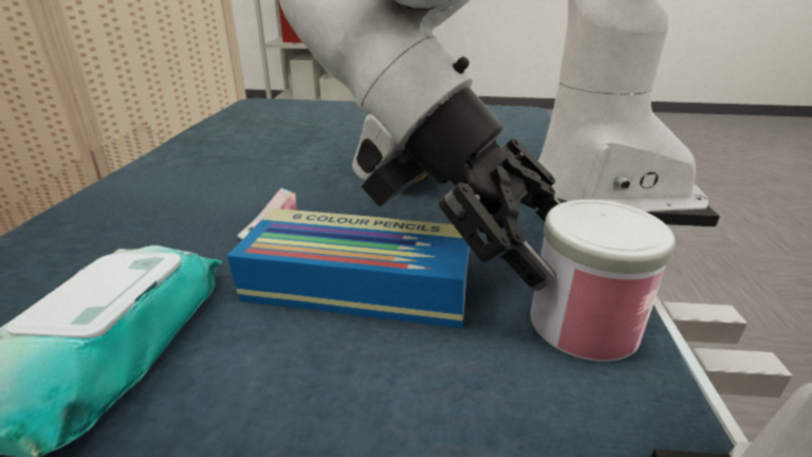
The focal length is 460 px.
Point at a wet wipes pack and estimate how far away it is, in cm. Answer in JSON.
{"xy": [79, 340], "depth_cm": 30.8}
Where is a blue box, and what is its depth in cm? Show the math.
Pixel: (356, 268)
Endpoints: (232, 249), (466, 277)
Apparent size = sqrt((466 - 232)**2 + (277 - 249)**2) = 236 px
Real size ~ 21.0 cm
Depth = focal length * real size / apparent size = 460 * 21.0 / 236 = 40.9 cm
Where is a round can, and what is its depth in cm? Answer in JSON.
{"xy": [604, 311], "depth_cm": 34.7}
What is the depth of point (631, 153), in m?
0.56
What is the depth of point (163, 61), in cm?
125.5
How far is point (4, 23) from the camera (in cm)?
101.6
